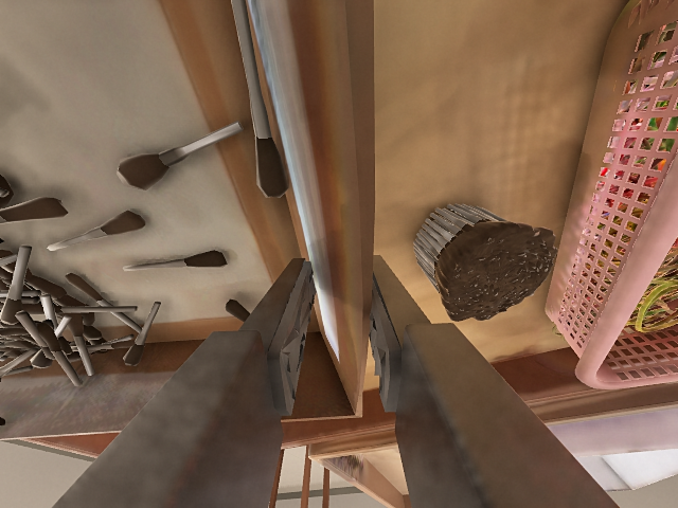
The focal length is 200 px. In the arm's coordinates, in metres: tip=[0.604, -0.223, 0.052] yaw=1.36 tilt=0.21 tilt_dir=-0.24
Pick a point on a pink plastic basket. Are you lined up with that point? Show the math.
Pink plastic basket: at (656, 247)
Going straight down, the gripper lands at: (337, 210)
Offset right in the picture ≈ 0.126 m
Offset up in the picture ≈ 0.000 m
Picture right, in the arm's axes = (cos(yaw), sin(yaw)) = (cos(1.36), sin(1.36)) = (0.209, 0.978)
Picture up, in the arm's axes = (-sin(yaw), cos(yaw)) = (-0.978, 0.209)
Move = offset right * picture right + offset up * picture up = 0.126 * (0.209, 0.978) + 0.000 * (-0.978, 0.209) = (0.026, 0.123) m
New position = tip + move = (0.604, -0.223) + (0.026, 0.123) = (0.630, -0.100) m
Distance to move = sqrt(0.026^2 + 0.123^2) = 0.126 m
Lined up (within 0.02 m)? 0.126 >= 0.02, so no
